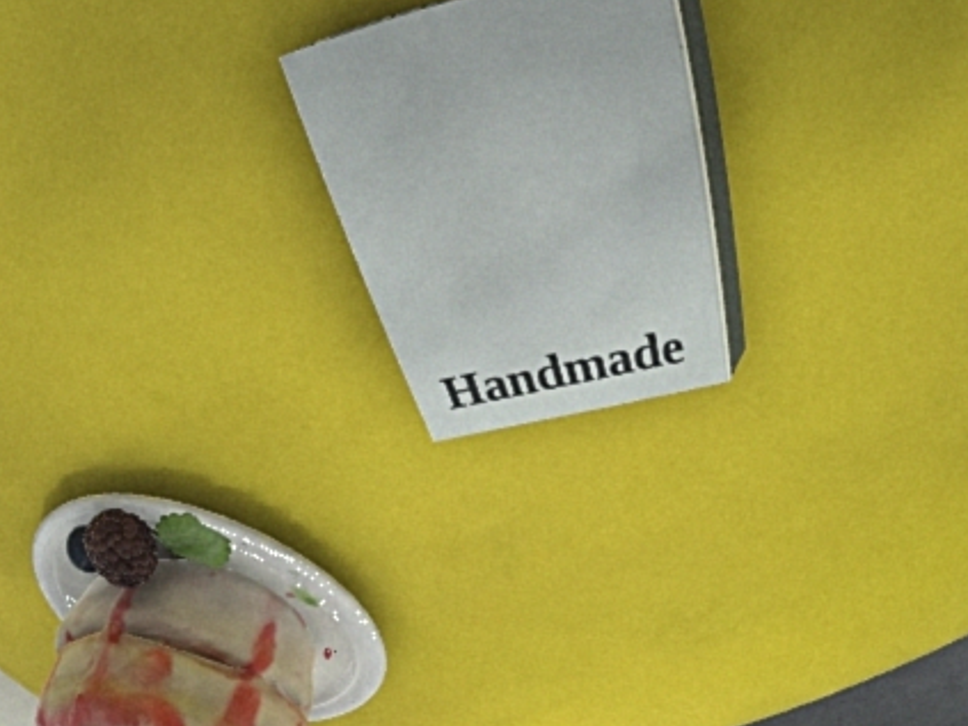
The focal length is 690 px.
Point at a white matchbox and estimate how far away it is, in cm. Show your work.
Pixel: (525, 243)
Opposite edges: (348, 236), (725, 160)
Span in the image = sqrt((725 - 348)^2 + (236 - 160)^2) = 385 px
Physical span ≈ 6.9 cm
Distance = focal length * physical span / span in the image = 690 * 6.9 / 385 = 12.4 cm
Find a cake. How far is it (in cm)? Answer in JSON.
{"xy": [227, 633], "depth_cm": 16.3}
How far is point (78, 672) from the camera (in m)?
0.141
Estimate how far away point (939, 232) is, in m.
0.134
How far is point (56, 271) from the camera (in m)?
0.133
